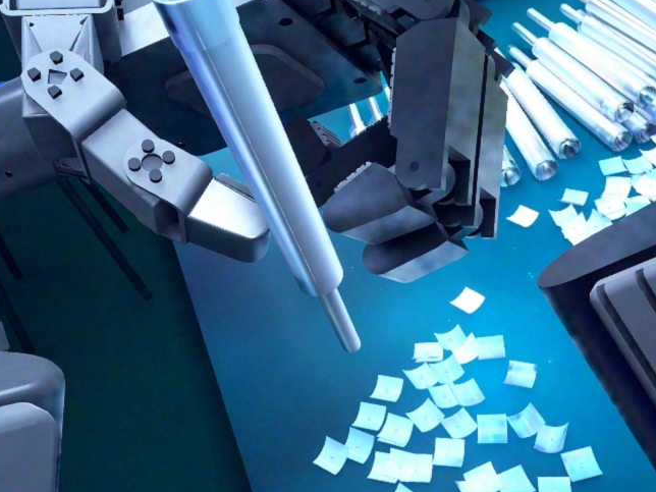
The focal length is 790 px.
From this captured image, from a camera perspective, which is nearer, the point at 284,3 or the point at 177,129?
the point at 284,3

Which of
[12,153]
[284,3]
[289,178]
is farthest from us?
[12,153]

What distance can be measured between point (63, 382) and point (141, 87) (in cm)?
24.4

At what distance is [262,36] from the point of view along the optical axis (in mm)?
282

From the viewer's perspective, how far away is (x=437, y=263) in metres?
0.27

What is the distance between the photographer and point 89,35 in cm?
25.4

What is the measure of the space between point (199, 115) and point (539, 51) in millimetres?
330

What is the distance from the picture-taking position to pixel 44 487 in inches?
2.89

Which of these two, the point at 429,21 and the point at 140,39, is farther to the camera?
the point at 140,39

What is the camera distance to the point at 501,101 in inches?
10.58

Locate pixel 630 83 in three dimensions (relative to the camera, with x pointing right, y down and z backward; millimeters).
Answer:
(193, -104, -499)

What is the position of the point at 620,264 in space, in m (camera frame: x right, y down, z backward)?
(0.025, 0.002, -0.068)

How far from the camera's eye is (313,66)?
309 mm

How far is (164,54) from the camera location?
28.6 centimetres

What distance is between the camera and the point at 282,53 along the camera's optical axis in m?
0.29

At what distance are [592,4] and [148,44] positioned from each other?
389 mm

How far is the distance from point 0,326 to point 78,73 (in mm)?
230
